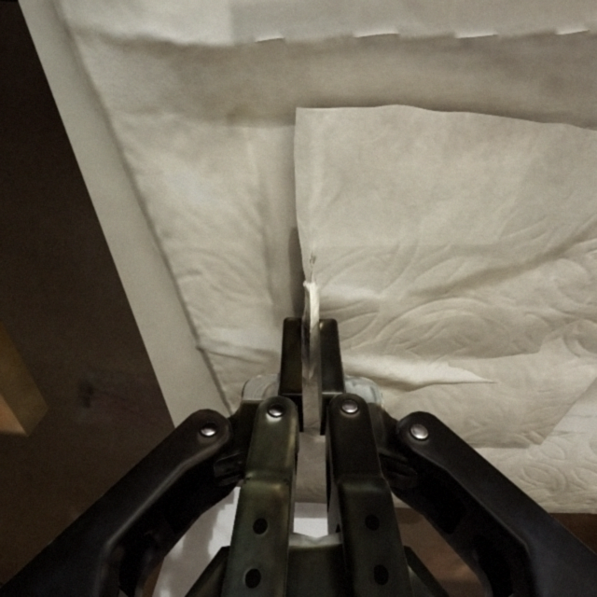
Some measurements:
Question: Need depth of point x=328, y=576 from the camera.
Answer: 75 millimeters

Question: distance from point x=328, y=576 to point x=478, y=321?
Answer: 113 millimeters

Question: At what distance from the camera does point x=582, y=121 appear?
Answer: 108 millimeters

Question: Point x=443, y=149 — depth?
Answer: 107 millimeters

